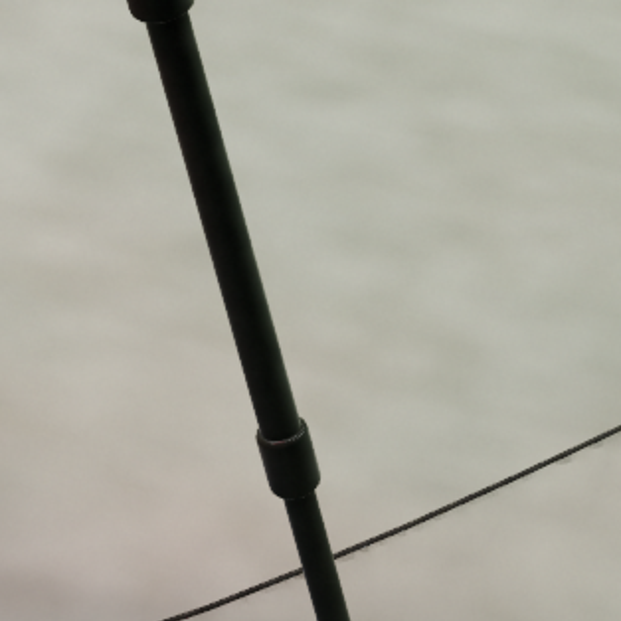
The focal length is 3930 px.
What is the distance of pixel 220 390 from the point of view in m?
2.485

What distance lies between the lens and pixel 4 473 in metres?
2.385

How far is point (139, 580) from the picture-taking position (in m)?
2.310

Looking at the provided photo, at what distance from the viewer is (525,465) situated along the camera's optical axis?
96.50 inches

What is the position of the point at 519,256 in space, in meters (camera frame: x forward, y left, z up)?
(2.659, -0.141, 0.037)

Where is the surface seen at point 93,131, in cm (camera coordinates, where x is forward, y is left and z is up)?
(273.8, 15.1, 12.5)

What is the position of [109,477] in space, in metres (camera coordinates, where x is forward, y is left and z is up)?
(2.393, 0.122, -0.102)

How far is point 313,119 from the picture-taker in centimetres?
278.4

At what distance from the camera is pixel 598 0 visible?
9.779 feet

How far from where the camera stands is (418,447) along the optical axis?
2455 millimetres

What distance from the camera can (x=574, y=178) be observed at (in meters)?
2.753

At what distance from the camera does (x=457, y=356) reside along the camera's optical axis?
2546mm
